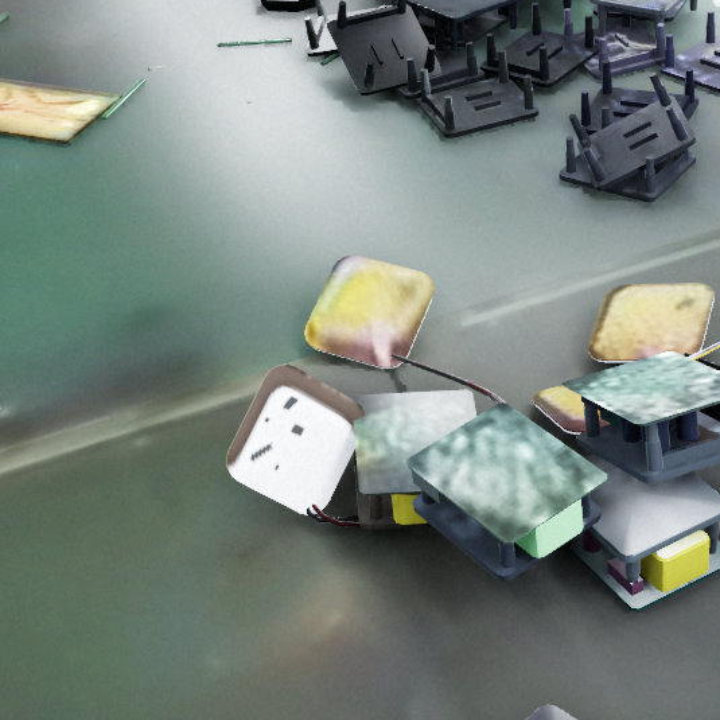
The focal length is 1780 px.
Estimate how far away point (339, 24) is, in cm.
80.1
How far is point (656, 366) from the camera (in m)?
0.541
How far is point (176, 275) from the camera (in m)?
0.688
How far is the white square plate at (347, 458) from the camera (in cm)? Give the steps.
True span ≈ 4.4 cm
Opposite edges: (338, 526), (357, 394)
Span in the image = √((357 - 338)² + (526 - 394)²) = 133 px
Depth = focal length · true span / span in the image = 1780 · 4.4 / 133 = 58.9 cm
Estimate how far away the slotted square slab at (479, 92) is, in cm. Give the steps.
True span ≈ 5.1 cm
Opposite edges: (420, 107), (531, 80)
Span in the image = √((531 - 420)² + (107 - 80)²) = 114 px
Depth = focal length · true span / span in the image = 1780 · 5.1 / 114 = 79.6 cm
